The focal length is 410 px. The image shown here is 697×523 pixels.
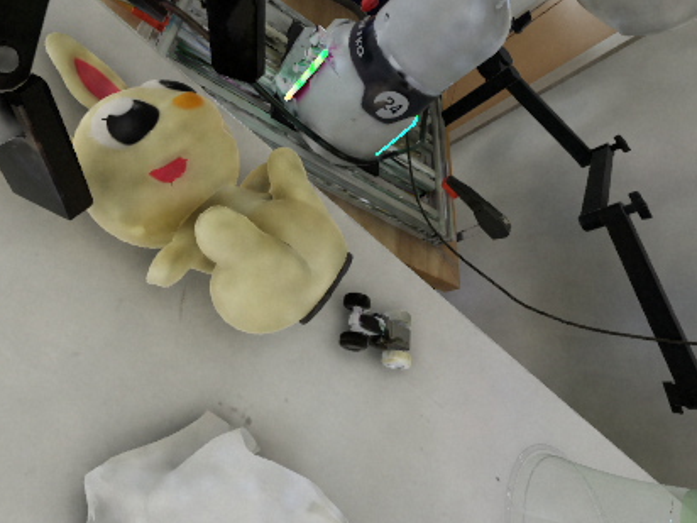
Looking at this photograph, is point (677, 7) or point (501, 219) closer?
point (677, 7)

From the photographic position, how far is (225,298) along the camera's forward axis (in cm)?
12.6

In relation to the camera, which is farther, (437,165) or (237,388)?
(437,165)

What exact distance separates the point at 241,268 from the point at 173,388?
0.053 m

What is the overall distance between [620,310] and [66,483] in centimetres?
112.0

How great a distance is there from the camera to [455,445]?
0.222 metres

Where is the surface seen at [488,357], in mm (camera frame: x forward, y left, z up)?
(262, -76, -50)

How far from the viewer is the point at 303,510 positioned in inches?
4.77

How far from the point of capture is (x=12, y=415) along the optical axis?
0.109 metres

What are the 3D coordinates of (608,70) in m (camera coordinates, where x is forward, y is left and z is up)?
(1.529, -0.924, 0.726)

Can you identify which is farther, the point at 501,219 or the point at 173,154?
the point at 501,219

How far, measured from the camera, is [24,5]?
5.9 centimetres

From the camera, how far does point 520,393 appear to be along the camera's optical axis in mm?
272

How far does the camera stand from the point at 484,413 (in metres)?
0.244

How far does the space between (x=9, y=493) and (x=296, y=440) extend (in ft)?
0.292

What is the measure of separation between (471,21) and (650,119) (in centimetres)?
121.6

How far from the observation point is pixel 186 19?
396 millimetres
